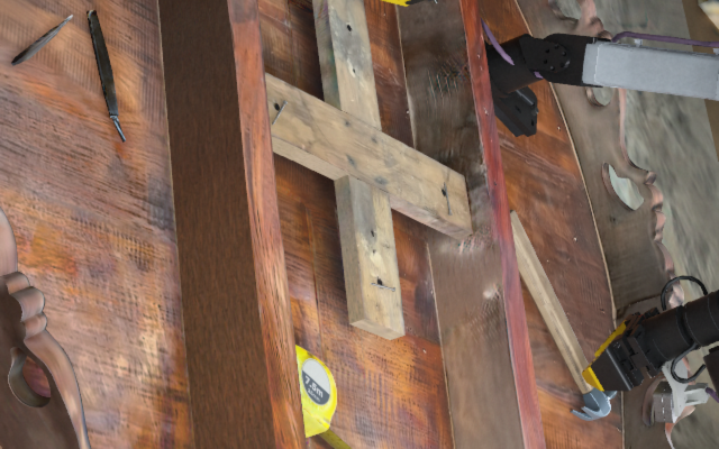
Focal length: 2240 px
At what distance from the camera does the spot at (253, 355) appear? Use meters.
2.10 m
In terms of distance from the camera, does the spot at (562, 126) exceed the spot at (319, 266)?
Yes
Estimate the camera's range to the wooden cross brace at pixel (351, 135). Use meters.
2.42 m
